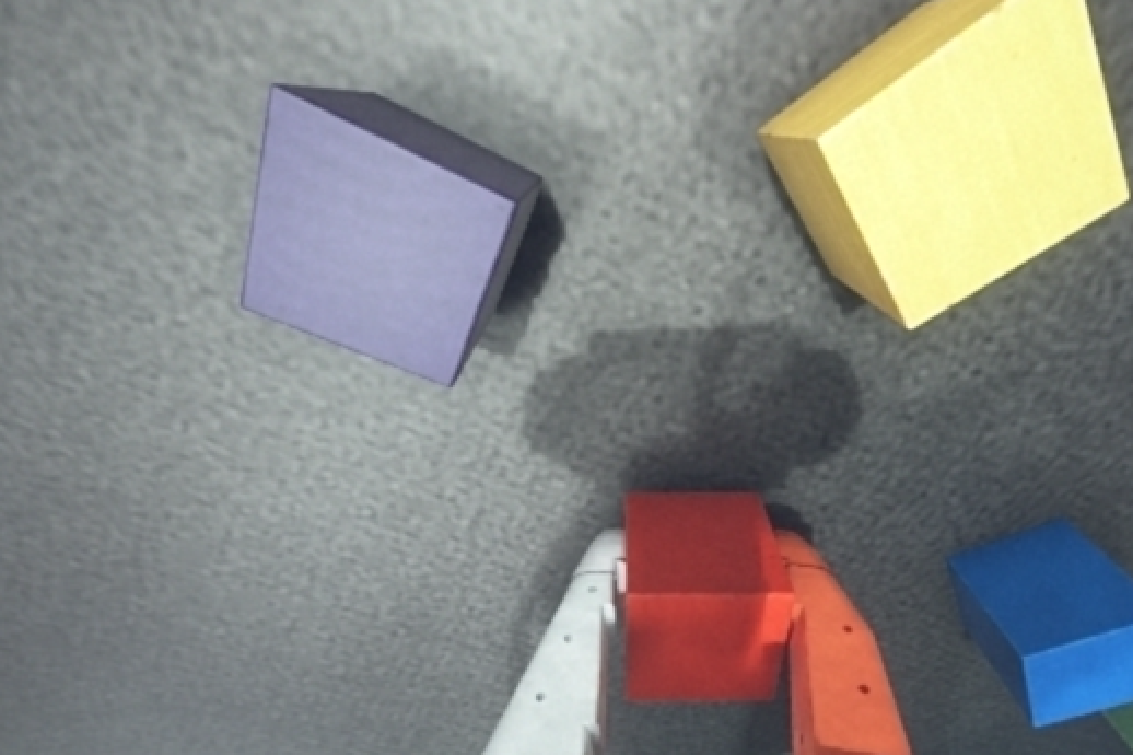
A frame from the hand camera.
Who's farther from the camera here, the yellow cube at (1013, 99) or the blue cube at (1068, 624)?
The blue cube
will need to grip the red cube at (714, 613), how wide is it
No need to be exact.
Around 3 centimetres
Between the purple cube at (410, 206) and the red cube at (714, 613), which is nearer the lens?
The purple cube
